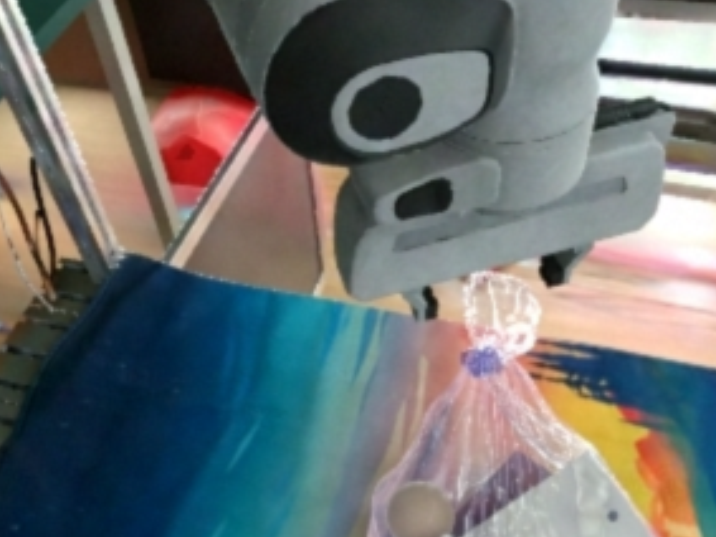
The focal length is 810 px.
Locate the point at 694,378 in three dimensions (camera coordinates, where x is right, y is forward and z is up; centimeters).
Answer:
(30.8, 76.0, -10.2)

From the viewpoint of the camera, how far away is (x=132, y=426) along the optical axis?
2.466 feet

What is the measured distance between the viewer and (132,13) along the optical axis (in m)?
2.241

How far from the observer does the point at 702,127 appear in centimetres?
208.3

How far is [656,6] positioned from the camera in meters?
1.304

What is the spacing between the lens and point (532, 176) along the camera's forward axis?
1.384ft

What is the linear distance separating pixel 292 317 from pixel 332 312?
0.042m

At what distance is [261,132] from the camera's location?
1213 mm

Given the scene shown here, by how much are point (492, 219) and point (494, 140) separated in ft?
0.268

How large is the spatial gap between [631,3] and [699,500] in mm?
882

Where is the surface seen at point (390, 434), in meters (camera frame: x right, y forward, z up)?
(0.029, 0.734, -0.152)

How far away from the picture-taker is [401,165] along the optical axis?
42.7cm

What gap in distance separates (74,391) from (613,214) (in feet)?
1.771

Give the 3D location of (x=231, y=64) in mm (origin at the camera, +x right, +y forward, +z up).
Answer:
(-357, 2282, 568)

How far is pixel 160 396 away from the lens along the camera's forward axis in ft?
2.538

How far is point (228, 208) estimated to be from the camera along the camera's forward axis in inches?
45.67
